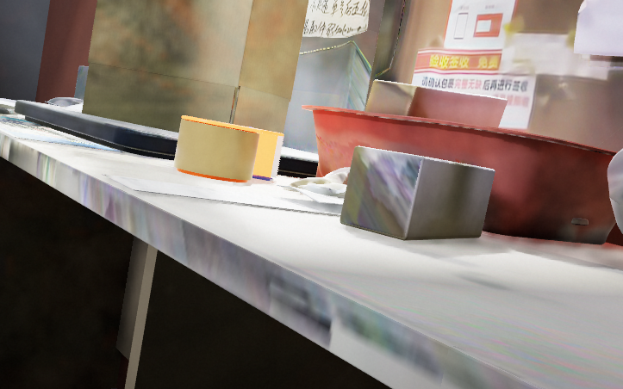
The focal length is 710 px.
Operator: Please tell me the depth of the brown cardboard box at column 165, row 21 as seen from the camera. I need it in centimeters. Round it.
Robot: 99
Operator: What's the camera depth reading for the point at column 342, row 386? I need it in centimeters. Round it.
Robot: 66
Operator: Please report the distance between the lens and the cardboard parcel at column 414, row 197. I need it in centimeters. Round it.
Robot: 49
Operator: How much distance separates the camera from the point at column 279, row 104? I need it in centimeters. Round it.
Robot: 105
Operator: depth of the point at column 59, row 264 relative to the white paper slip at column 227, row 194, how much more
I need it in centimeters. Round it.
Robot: 130
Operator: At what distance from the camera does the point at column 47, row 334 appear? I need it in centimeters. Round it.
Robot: 189
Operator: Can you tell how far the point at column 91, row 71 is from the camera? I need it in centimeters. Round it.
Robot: 104
